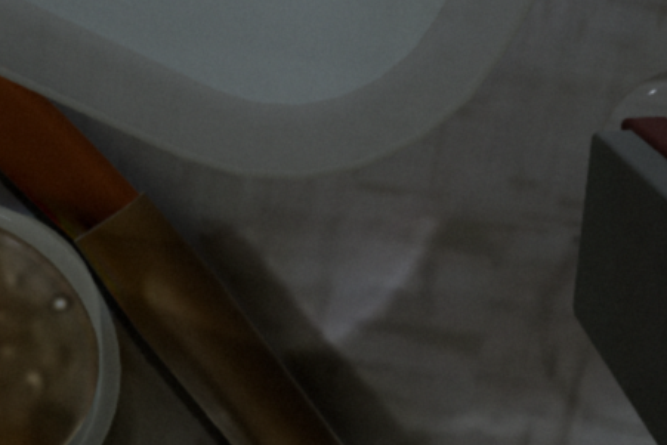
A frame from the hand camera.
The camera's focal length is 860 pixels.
The lateral shift required before the jaws line up with the orange-tipped brown stick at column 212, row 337 is 0.4 in left.
The move that takes the tool tip to the surface at column 46, row 423, in its own frame, is 1.5 in left, 2.2 in down and 1.9 in forward.
Relative to the end effector, the surface at column 52, row 392 falls on the left.
